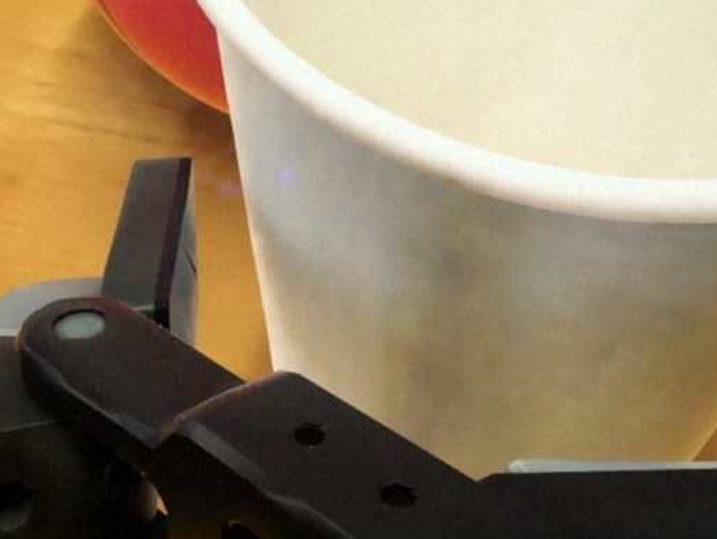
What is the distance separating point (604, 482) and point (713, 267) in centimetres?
3.0

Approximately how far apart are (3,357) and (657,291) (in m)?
0.061

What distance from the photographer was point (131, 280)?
12.5 centimetres

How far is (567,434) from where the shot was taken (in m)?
0.147

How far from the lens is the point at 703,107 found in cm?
18.7

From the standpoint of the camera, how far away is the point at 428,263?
0.412 feet

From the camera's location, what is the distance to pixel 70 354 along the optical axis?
10.9 cm

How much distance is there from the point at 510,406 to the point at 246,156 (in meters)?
0.040

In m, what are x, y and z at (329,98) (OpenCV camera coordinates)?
(-0.003, -0.015, 0.111)

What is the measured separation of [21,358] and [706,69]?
4.46 inches

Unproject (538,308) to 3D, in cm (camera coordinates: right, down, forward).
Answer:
(1.7, 0.4, 12.6)

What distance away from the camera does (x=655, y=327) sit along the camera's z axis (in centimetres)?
12.8

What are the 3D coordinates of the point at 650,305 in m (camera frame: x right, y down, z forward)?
(0.028, 0.003, 0.124)

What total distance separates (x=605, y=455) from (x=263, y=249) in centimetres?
4.7

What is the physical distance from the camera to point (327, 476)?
0.089 meters

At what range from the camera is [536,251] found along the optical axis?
4.65 inches

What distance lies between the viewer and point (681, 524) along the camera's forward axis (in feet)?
0.313
